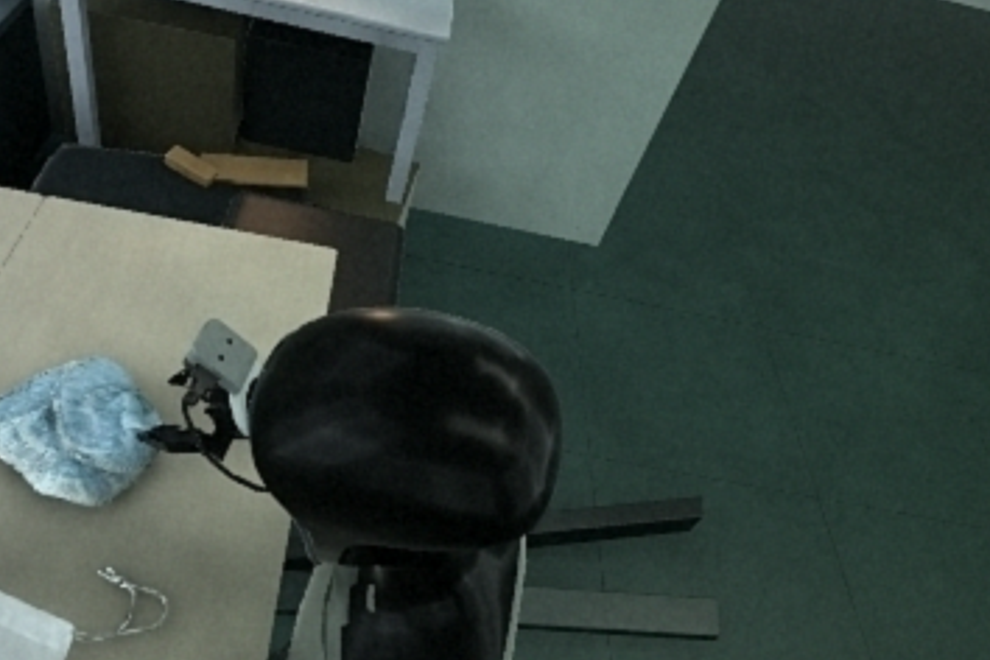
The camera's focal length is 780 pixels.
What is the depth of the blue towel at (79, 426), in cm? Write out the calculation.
True size: about 13.5 cm
Edge pixels: (22, 472), (133, 385)
Size in pixels = sqrt((133 - 22)^2 + (472 - 385)^2) = 141 px
Distance from the camera = focal length * true size / size in pixels = 780 * 13.5 / 141 = 74.7 cm
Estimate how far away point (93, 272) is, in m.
0.96
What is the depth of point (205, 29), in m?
1.80
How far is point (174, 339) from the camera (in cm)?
91.8
